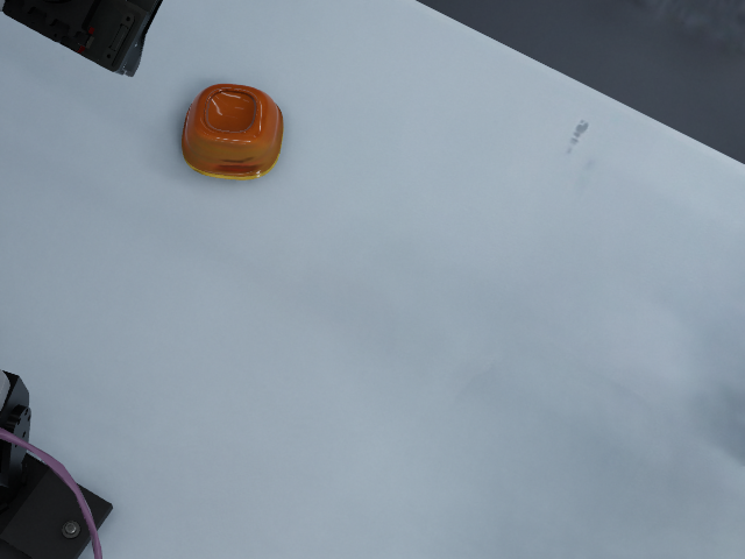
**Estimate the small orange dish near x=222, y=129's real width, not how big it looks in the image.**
0.10m.

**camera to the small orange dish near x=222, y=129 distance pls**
1.55m.

